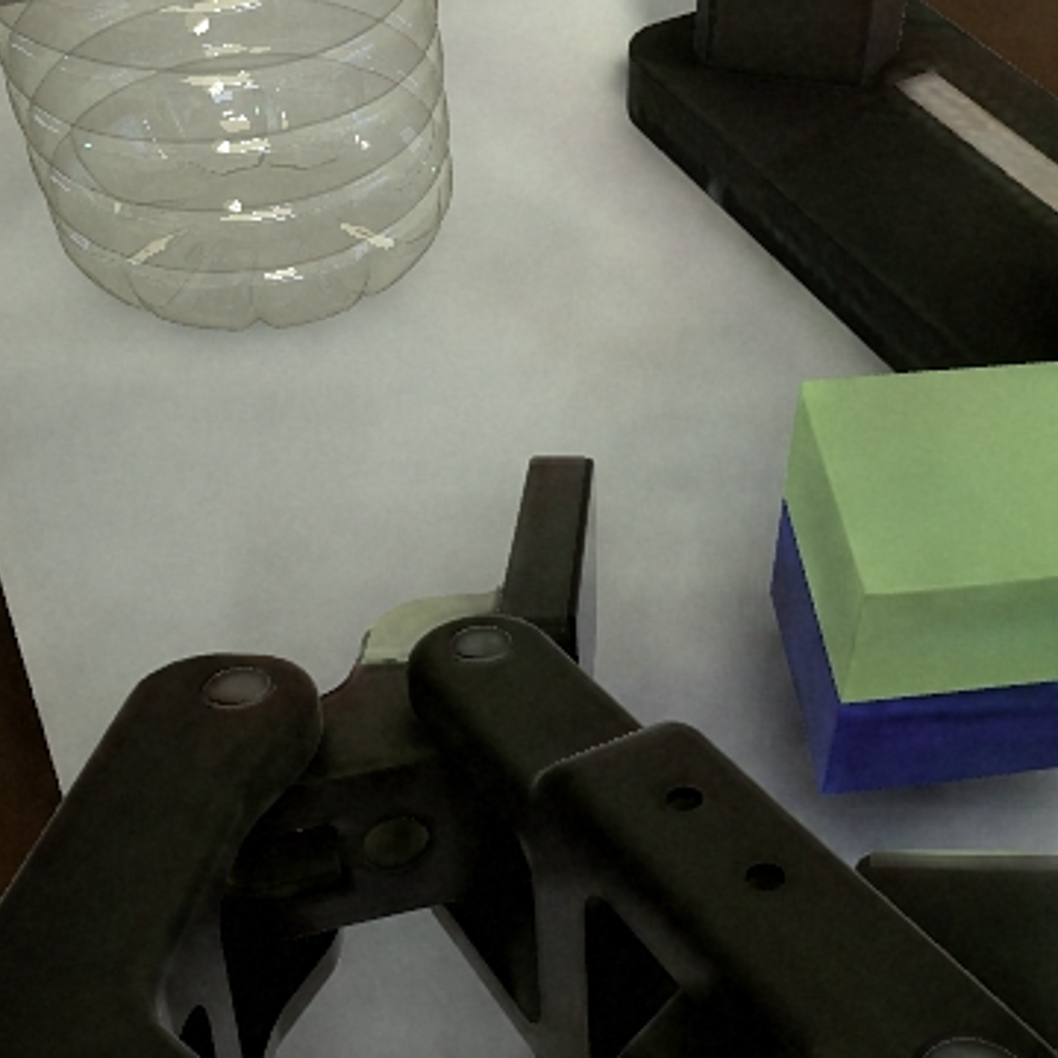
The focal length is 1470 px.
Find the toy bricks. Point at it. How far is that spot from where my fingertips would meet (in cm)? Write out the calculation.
Where the fingertips would meet: pixel (904, 506), depth ≈ 17.2 cm
Toy bricks: pixel (936, 559), depth ≈ 15.0 cm
Forward = object depth - fingertip depth = 15.0 - 17.2 = -2.2 cm
Right of the fingertips ≈ 0.0 cm
Down from the fingertips ≈ 0.6 cm
Total distance = √(forward² + right² + down²) = √((-2.2)² + 0.0² + 0.6²) = 2.3 cm
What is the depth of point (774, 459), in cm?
22.0
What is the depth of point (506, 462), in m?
0.217
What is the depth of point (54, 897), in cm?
9.1
